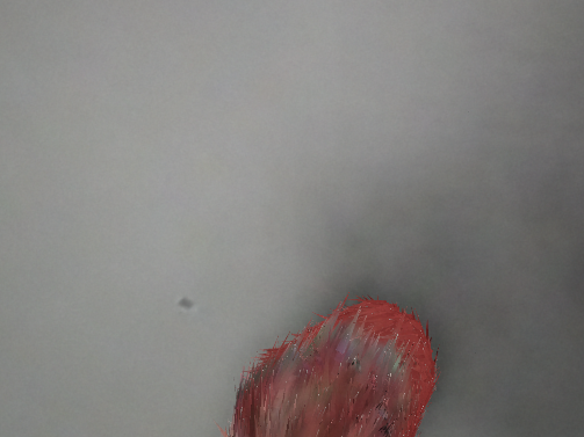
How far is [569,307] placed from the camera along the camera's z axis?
7.13 inches

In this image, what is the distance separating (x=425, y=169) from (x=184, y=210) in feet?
0.264

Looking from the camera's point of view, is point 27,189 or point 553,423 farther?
point 27,189

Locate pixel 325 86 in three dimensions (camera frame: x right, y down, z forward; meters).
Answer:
(0.010, -0.041, 0.181)

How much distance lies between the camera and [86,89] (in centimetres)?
19.9

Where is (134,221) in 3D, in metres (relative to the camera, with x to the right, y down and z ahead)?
(-0.054, 0.001, 0.207)

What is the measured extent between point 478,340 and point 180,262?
0.335 ft

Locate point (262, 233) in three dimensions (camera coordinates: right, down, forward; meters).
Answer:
(-0.009, 0.005, 0.197)

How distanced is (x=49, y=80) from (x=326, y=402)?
138 mm

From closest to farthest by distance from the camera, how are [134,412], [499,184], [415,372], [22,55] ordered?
[415,372] < [499,184] < [22,55] < [134,412]

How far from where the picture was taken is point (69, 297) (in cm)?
22.0

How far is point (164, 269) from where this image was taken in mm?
209

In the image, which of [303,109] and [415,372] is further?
[303,109]

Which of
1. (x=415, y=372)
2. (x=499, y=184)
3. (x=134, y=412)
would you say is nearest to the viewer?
(x=415, y=372)

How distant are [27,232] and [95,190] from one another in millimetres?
32

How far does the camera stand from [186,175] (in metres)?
0.198

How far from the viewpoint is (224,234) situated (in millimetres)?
200

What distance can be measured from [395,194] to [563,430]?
3.71 inches

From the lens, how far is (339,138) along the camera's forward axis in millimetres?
184

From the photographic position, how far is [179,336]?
21.4 centimetres

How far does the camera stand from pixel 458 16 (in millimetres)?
168

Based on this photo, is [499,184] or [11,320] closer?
[499,184]

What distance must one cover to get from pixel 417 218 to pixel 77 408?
147mm
